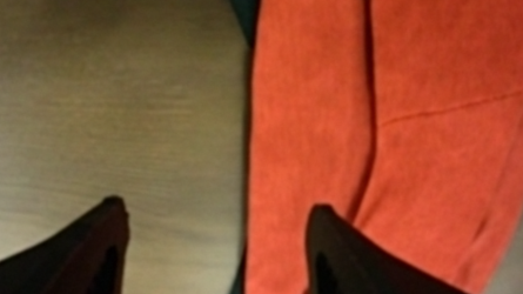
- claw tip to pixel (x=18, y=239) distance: 6.3 inches.
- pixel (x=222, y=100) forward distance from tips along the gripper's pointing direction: 2.9 inches.
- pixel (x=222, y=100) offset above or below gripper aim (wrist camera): Up: 0.2 inches.
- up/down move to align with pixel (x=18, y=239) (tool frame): Down: 3.1 inches.
